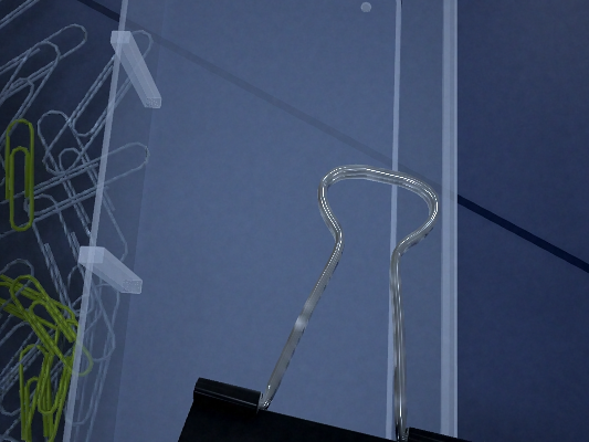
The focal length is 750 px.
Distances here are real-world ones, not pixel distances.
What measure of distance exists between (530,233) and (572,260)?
1.2cm

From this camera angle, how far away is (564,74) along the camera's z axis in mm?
203

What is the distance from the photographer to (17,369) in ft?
0.592

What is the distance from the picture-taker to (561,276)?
188mm

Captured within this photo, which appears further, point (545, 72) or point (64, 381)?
point (545, 72)

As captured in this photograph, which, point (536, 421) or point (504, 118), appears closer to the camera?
point (536, 421)

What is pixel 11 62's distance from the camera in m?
0.203

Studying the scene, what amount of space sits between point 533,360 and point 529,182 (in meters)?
0.046

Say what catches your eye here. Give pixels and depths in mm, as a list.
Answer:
- black binder clip (243, 421): 106 mm

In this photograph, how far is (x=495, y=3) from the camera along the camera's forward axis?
0.688 feet

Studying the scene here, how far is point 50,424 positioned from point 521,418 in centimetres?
11.2

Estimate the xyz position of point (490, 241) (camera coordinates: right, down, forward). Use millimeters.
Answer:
(50, 5, 191)

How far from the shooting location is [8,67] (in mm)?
202

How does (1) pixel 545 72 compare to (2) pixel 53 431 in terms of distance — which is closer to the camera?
(2) pixel 53 431

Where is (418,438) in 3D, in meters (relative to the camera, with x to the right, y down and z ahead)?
(0.017, 0.030, 0.103)

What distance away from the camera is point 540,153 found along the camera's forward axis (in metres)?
0.197

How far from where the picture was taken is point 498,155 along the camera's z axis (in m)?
0.198
